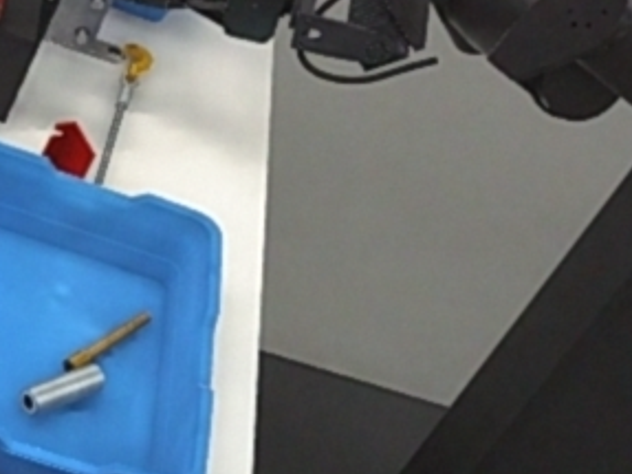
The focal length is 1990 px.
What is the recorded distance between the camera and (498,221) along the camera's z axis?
334.1 centimetres

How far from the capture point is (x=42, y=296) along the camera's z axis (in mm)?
1687

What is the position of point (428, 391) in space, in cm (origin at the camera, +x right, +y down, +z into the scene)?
(16.7, 22.9, 297.6)

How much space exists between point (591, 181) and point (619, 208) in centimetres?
145.0

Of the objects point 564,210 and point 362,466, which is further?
point 564,210

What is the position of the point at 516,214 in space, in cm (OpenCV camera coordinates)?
(33.4, -3.6, 337.4)

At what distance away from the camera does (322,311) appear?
9.827 ft

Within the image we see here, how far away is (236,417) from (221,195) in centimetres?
27.4

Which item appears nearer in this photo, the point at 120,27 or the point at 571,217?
the point at 120,27

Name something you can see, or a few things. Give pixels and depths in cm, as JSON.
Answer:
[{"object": "short metal cylinder", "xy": [69, 389], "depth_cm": 159.5}, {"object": "blue bin", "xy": [29, 270], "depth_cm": 170.1}, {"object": "cable", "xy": [128, 84], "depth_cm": 191.5}]

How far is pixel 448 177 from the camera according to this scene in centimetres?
336.4

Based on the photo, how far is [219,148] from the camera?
76.00 inches

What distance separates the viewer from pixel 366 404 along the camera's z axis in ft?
8.51

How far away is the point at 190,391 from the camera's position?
5.256ft

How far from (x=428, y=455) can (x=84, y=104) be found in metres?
0.71

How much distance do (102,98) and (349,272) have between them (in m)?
1.22

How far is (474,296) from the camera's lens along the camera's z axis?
3.18 metres
